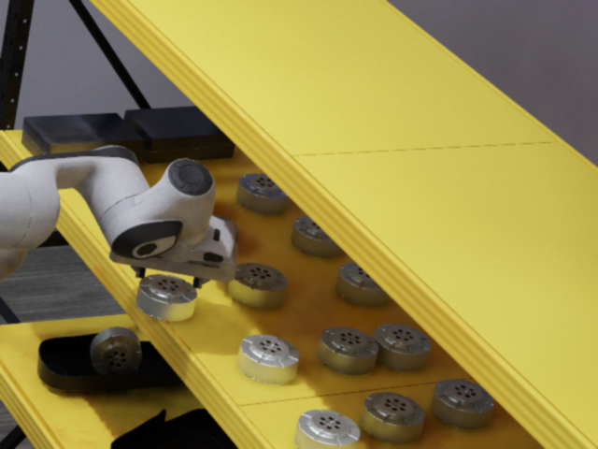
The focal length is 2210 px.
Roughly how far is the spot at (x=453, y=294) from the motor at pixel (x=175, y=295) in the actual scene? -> 0.76 meters
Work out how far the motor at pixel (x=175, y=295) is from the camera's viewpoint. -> 3.47 meters
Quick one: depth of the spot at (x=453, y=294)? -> 2.83 meters
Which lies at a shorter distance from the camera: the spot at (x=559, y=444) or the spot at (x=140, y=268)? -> the spot at (x=559, y=444)
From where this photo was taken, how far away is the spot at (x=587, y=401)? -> 2.65 meters
